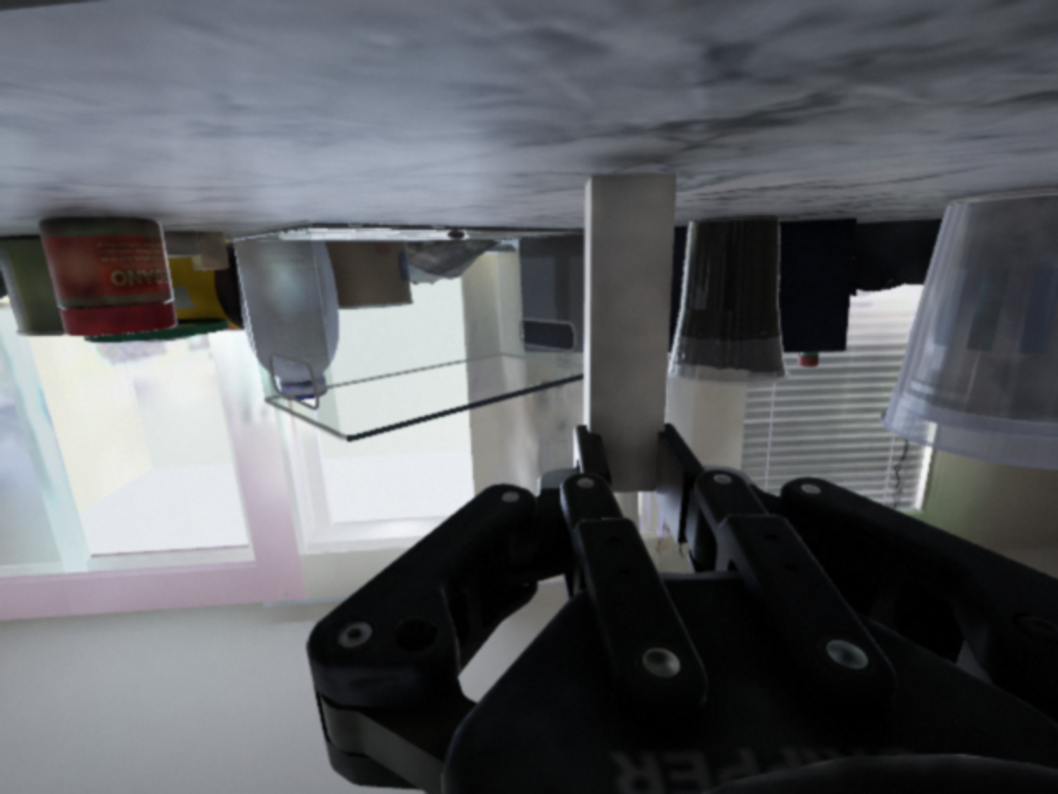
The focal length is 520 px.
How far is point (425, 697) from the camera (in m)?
0.077
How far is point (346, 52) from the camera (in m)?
0.065
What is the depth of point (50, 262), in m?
0.230
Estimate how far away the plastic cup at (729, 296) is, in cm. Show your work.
Actual span ~ 12.1 cm
Edge pixels: (729, 217), (729, 385)
Span in the image = 385 - 217 = 168 px
Depth = focal length * actual span / span in the image = 520 * 12.1 / 168 = 37.5 cm
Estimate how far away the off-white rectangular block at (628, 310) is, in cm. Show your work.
Actual span ~ 9.4 cm
Edge pixels: (627, 492), (630, 173)
Span in the image = sqrt((630 - 627)**2 + (492 - 173)**2) = 319 px
Depth = focal length * actual span / span in the image = 520 * 9.4 / 319 = 15.3 cm
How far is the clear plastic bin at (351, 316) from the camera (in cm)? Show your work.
Actual span ~ 12.7 cm
Edge pixels: (408, 221), (408, 426)
Span in the image = 426 - 221 = 205 px
Depth = focal length * actual span / span in the image = 520 * 12.7 / 205 = 32.2 cm
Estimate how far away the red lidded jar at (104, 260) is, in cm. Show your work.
Actual span ~ 4.0 cm
Edge pixels: (102, 215), (108, 307)
Span in the image = sqrt((108 - 102)**2 + (307 - 215)**2) = 92 px
Depth = focal length * actual span / span in the image = 520 * 4.0 / 92 = 22.6 cm
